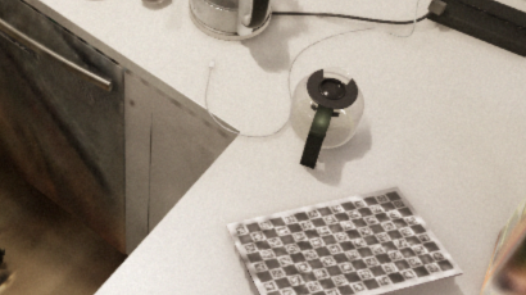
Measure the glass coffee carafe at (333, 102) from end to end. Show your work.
Actual size ≈ 13.1 cm
Opposite edges: (296, 133), (357, 83)
Size in the image = √((357 - 296)² + (133 - 83)²) = 79 px
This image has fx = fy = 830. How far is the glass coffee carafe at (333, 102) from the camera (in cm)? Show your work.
Distance from the camera = focal length × actual size / size in the image = 830 × 13.1 / 79 = 137.6 cm
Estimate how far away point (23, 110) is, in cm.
194.5
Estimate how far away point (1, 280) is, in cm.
217.9
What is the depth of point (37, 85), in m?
1.809
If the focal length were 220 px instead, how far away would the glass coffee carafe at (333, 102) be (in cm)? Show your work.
Distance from the camera = focal length × actual size / size in the image = 220 × 13.1 / 79 = 36.5 cm
